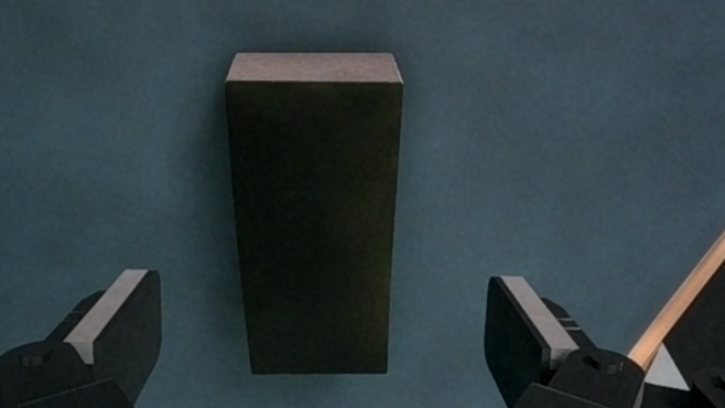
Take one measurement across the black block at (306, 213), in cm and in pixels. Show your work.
Real size ~ 4.7 cm
Opposite edges: (234, 213), (395, 213)
Apparent size = 395 - 234 = 161 px
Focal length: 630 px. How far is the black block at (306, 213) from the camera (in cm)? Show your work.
Distance from the camera = focal length * real size / apparent size = 630 * 4.7 / 161 = 18.4 cm
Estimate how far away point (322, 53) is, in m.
0.187
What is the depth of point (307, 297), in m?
0.202
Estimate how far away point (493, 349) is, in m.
0.143
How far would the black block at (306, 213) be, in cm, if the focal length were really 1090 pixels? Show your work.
Distance from the camera = focal length * real size / apparent size = 1090 * 4.7 / 161 = 31.8 cm
